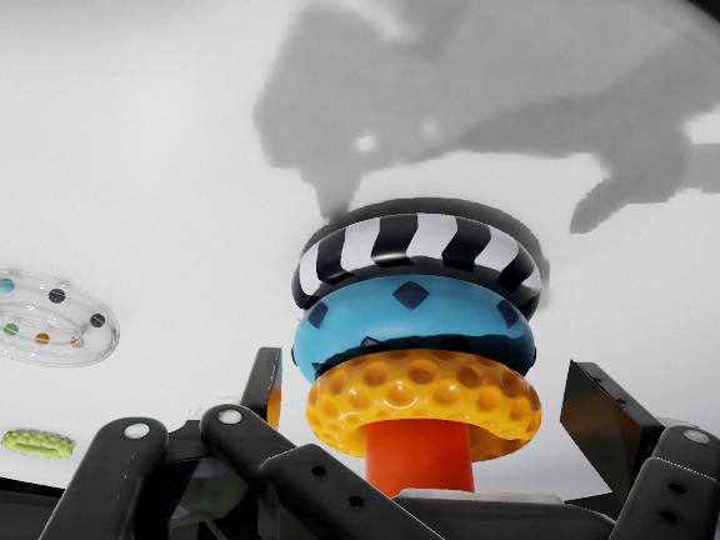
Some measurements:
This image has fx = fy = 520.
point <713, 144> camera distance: 17.4cm
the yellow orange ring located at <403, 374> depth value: 16.9cm
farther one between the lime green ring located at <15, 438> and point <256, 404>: the lime green ring located at <15, 438>
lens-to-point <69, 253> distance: 23.1cm
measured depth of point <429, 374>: 17.0cm
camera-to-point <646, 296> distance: 25.3cm
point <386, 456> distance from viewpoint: 18.0cm
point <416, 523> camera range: 7.9cm
